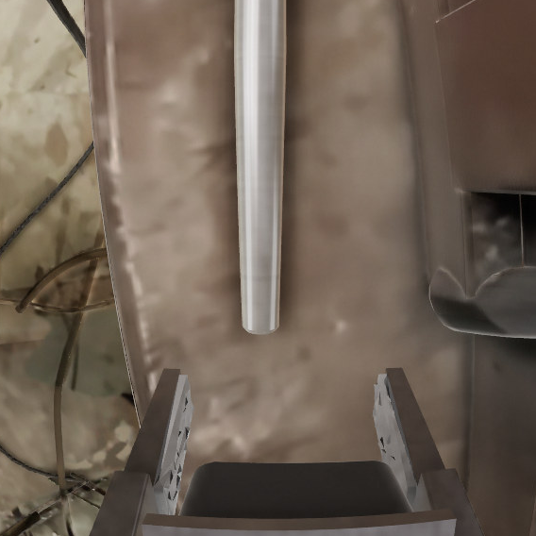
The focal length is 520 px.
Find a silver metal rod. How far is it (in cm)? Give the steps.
Pixel: (261, 77)
Opposite edges: (234, 92), (284, 92)
Span in pixels = 284 - 234 = 50 px
True span ≈ 1.4 cm
Distance from the camera = focal length * true span / span in pixels = 520 * 1.4 / 50 = 14.6 cm
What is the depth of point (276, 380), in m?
0.17
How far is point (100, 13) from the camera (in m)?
0.14
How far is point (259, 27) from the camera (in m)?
0.14
